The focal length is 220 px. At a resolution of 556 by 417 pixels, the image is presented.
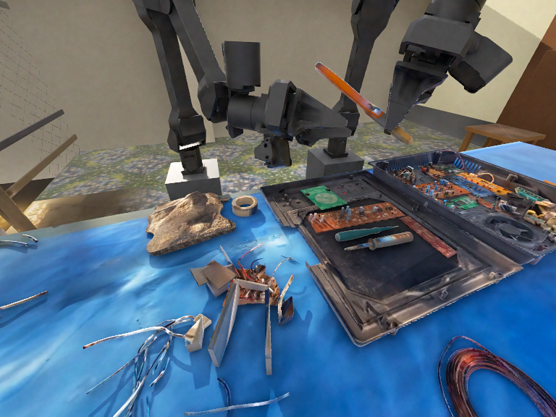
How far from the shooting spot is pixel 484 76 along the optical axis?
25.8 centimetres

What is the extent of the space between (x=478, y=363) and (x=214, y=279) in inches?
12.57

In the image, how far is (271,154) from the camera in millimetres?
343

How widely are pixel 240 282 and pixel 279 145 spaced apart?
0.710ft

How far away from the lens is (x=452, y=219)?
0.413 metres

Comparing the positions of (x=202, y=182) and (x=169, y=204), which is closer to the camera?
(x=169, y=204)

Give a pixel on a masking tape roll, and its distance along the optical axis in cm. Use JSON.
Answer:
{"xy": [247, 211], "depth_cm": 45.1}

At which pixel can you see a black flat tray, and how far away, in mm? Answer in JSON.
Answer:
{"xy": [396, 272], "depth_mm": 334}

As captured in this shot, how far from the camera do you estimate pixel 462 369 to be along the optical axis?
23.1 centimetres

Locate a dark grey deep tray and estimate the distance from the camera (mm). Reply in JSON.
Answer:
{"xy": [504, 229], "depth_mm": 399}

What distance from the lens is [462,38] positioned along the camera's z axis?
0.209 m

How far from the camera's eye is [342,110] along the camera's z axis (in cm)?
62.0

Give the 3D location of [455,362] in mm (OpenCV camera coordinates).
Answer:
(191, 166, 236)

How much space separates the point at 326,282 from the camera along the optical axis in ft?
1.041

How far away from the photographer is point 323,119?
0.299 meters

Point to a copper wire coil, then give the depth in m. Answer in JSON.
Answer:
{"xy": [456, 366], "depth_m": 0.233}

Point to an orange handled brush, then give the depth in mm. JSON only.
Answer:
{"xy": [333, 77], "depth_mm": 328}

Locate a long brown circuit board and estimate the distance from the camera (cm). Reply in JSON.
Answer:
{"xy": [364, 214], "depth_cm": 45.1}

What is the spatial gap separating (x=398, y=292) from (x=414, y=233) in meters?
0.149

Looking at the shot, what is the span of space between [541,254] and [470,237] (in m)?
0.082

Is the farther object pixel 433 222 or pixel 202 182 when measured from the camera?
pixel 202 182

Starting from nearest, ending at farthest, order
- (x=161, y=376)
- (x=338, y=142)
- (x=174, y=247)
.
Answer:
1. (x=161, y=376)
2. (x=174, y=247)
3. (x=338, y=142)

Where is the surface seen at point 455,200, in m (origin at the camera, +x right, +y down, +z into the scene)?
(0.398, -0.017, 0.492)
